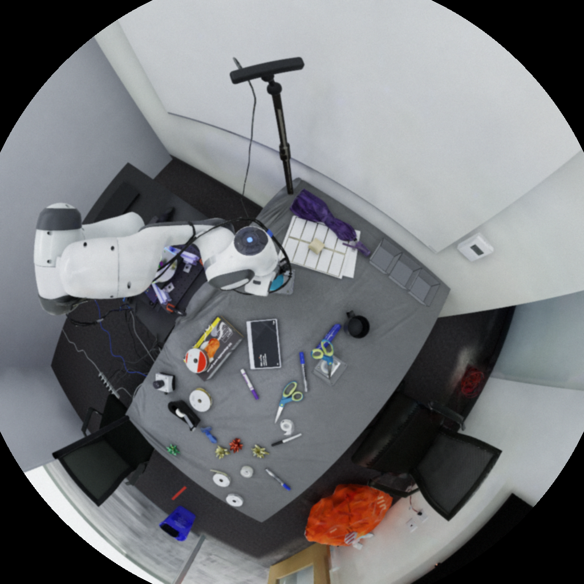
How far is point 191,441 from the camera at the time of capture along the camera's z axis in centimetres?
79.9

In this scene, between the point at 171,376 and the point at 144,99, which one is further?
the point at 144,99

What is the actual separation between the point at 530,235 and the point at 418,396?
5.001ft

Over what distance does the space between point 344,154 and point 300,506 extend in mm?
2451

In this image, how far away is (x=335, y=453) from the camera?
775 millimetres

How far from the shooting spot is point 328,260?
0.911m

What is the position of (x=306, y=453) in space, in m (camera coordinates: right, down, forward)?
(0.062, 0.689, 0.780)

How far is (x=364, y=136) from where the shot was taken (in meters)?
0.540

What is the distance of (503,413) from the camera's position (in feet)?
3.103

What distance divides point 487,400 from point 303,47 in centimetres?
239.2

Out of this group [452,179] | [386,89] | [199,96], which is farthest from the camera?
[199,96]

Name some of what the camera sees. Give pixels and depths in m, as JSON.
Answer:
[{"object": "black box", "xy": [223, 338], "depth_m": 0.819}, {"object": "red white ribbon spool", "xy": [199, 353], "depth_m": 0.783}, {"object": "orange bag", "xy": [365, 505], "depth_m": 1.025}, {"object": "chair", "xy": [403, 436], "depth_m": 0.995}]

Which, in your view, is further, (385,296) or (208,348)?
(385,296)

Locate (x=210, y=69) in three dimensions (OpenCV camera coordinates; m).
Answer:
(-0.334, -0.909, 0.538)

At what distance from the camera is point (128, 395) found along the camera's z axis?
4.998ft

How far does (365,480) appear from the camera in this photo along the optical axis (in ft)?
4.388

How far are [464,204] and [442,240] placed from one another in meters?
0.218

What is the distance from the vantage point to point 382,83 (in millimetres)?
340
